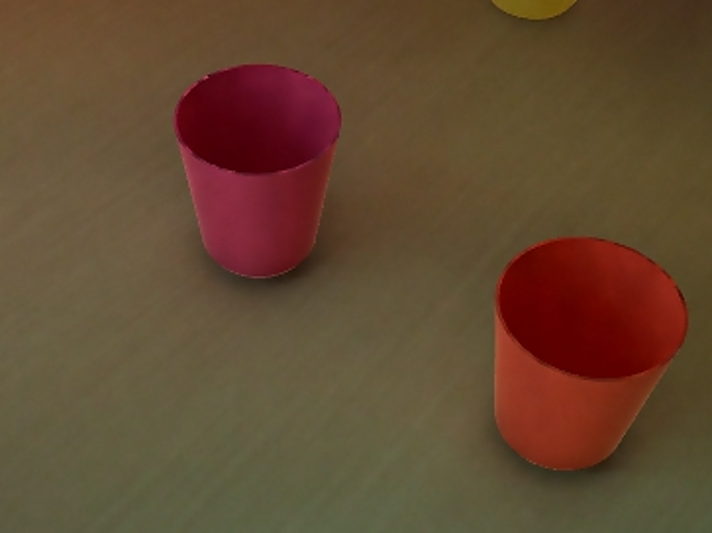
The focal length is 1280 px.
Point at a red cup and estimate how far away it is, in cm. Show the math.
Location: (585, 373)
Edges: (591, 237), (591, 466)
Apparent size = 466 - 237 = 229 px
Actual size: about 9.9 cm
Distance = focal length * actual size / apparent size = 1280 * 9.9 / 229 = 55.3 cm
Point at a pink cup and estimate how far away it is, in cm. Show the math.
Location: (269, 142)
Edges: (224, 268), (269, 65)
Apparent size = sqrt((269 - 224)^2 + (268 - 65)^2) = 208 px
Actual size: about 10.0 cm
Distance = focal length * actual size / apparent size = 1280 * 10.0 / 208 = 61.5 cm
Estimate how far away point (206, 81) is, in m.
0.61
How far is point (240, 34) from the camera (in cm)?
75.8
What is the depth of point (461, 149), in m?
0.69
